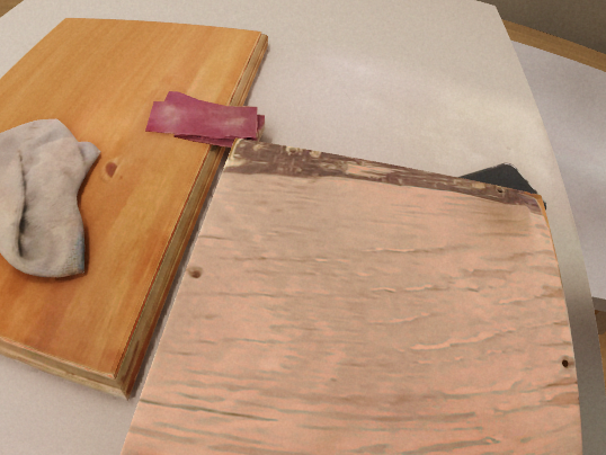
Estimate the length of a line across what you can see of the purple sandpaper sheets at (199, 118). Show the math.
Physical size ≈ 10.7 cm
Edges: (150, 110), (263, 130)
Size in the image = √((263 - 150)² + (130 - 110)²) = 115 px
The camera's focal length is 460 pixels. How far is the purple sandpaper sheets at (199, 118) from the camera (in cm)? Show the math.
Distance = focal length · physical size / size in the image = 460 · 10.7 / 115 = 42.8 cm
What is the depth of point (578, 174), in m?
0.55
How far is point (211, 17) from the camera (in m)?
0.60
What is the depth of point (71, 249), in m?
0.30
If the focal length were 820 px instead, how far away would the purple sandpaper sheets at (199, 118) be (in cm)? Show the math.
Distance = focal length · physical size / size in the image = 820 · 10.7 / 115 = 76.3 cm
